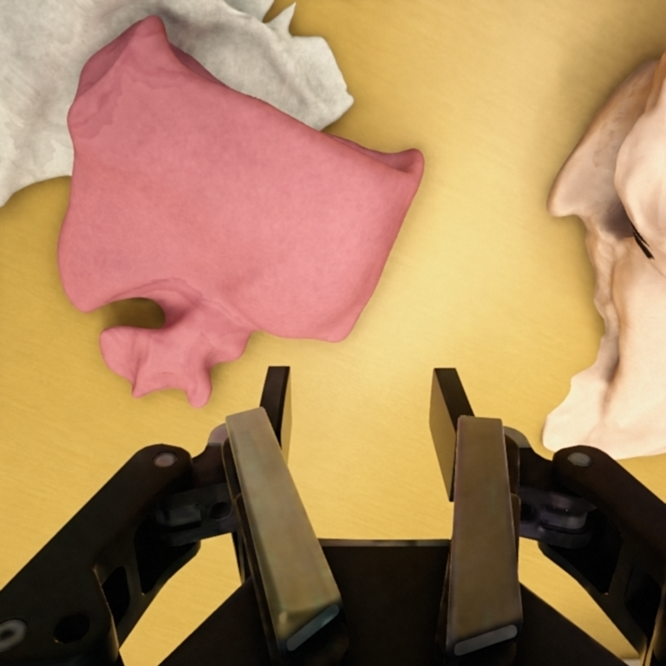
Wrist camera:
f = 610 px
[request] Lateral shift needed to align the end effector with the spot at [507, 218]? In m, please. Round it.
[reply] Measured sideways from the fingers, the position of the spot at [507, 218] is 0.09 m right.
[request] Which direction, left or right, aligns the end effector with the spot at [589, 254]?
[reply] Measured against the claw, the spot at [589, 254] lies right.
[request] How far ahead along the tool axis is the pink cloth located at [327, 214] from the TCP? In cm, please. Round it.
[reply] Ignoring sideways offset, the pink cloth located at [327, 214] is ahead of the fingertips along the tool axis by 12 cm.
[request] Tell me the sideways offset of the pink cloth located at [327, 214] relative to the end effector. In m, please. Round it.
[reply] Measured left/right from the fingertips, the pink cloth located at [327, 214] sits 0.01 m left.
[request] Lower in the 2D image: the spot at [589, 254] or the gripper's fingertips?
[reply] The gripper's fingertips are lower in the 2D image.
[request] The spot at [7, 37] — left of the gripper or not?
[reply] Yes
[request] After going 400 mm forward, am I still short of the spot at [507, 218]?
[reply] No
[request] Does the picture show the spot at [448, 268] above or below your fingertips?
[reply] The spot at [448, 268] appears above the fingertips in the picture.
